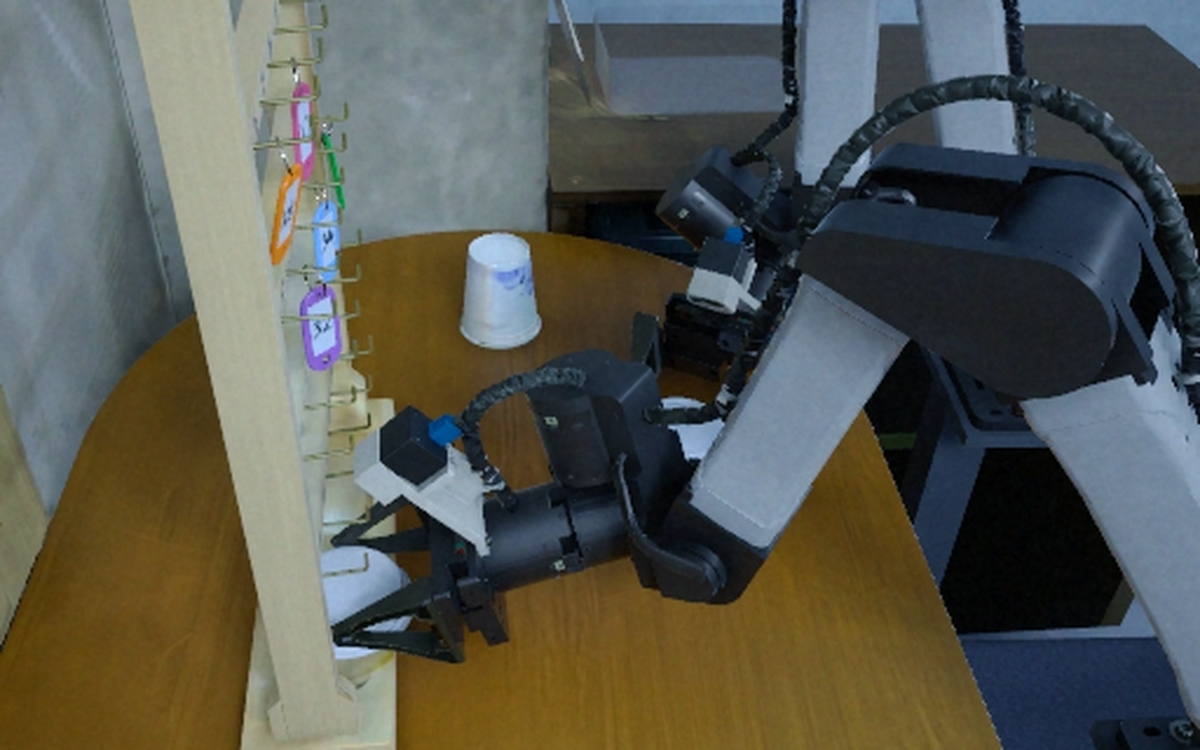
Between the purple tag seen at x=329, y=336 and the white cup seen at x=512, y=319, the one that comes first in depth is the purple tag.
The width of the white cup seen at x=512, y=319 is 5.7cm.
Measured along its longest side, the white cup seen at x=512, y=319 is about 9.6cm.
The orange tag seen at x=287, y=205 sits 49.3cm from the camera.
